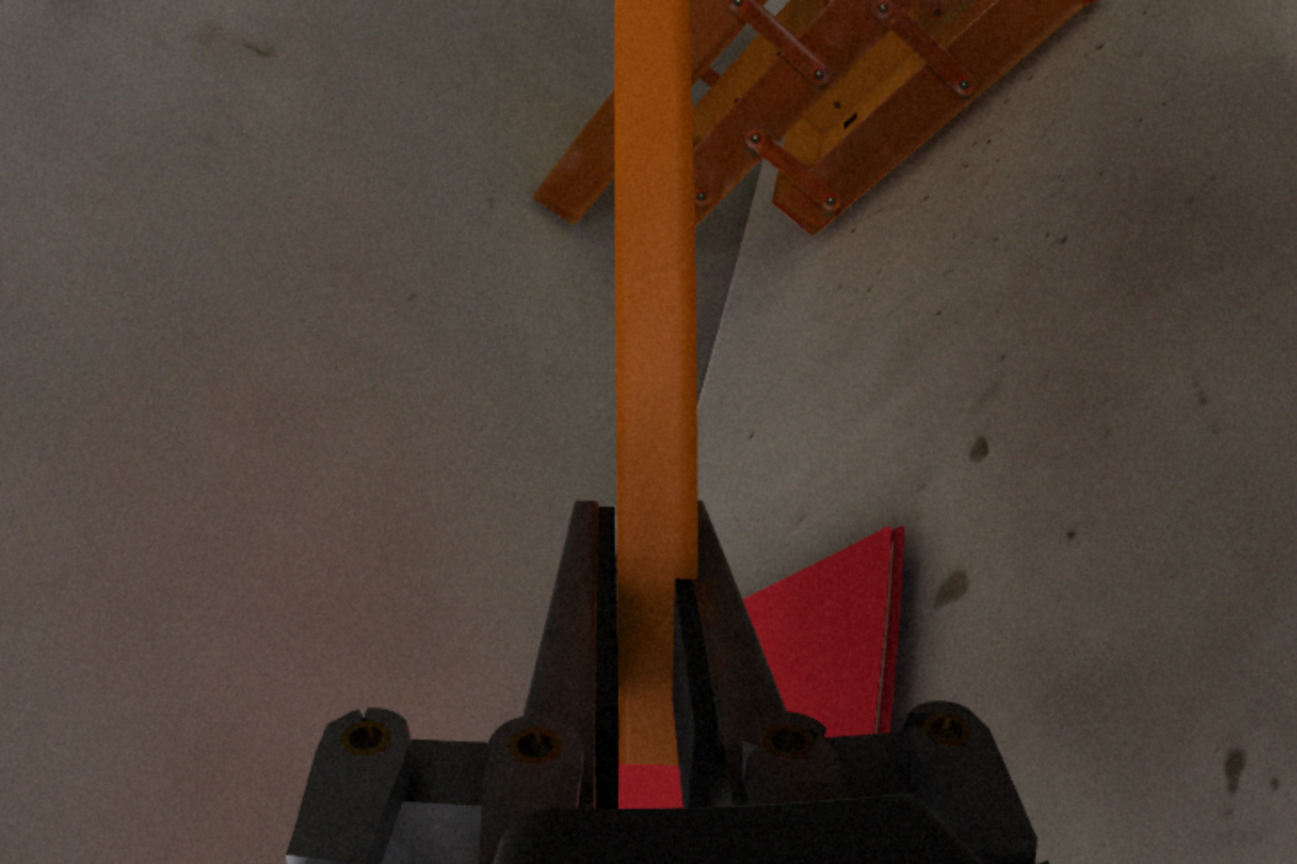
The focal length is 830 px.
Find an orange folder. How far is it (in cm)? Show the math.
Pixel: (665, 38)
Edges: (614, 265), (694, 264)
Span in the image = √((694 − 614)² + (265 − 264)²) = 80 px
Actual span ≈ 1.3 cm
Depth = focal length × actual span / span in the image = 830 × 1.3 / 80 = 13.5 cm
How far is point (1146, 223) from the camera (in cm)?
35.0
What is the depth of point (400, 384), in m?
0.60
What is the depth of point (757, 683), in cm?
10.4
